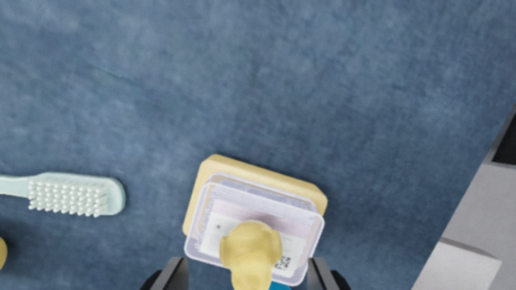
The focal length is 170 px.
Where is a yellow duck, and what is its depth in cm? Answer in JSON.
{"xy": [247, 245], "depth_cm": 9.5}
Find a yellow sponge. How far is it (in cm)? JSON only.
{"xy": [292, 184], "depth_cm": 14.4}
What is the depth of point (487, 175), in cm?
94.3
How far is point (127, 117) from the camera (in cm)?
16.1
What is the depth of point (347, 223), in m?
0.176
